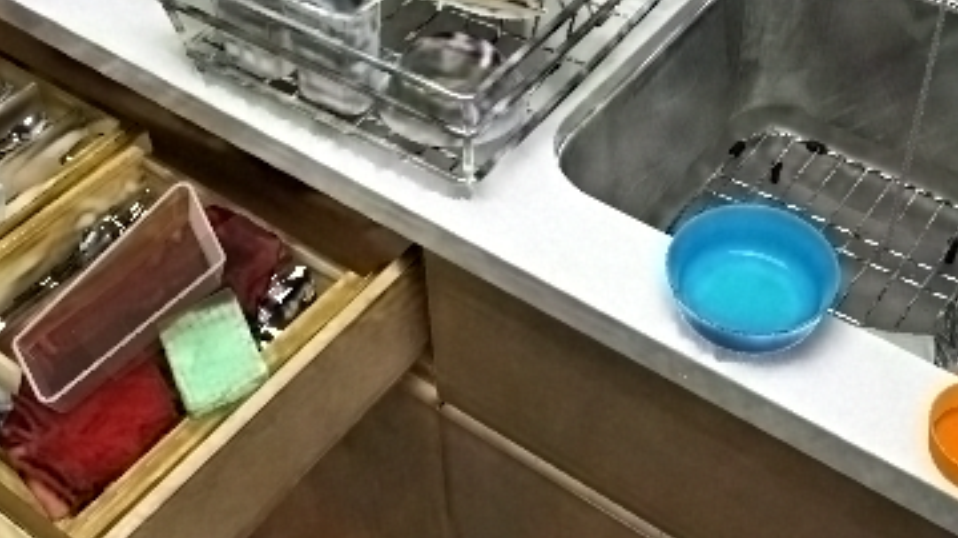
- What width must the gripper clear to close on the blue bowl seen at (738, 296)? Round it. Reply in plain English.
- I'd say 12 centimetres.
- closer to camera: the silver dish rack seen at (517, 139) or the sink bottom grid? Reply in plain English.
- It's the silver dish rack.
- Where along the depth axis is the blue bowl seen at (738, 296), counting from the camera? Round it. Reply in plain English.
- 93 centimetres or so.
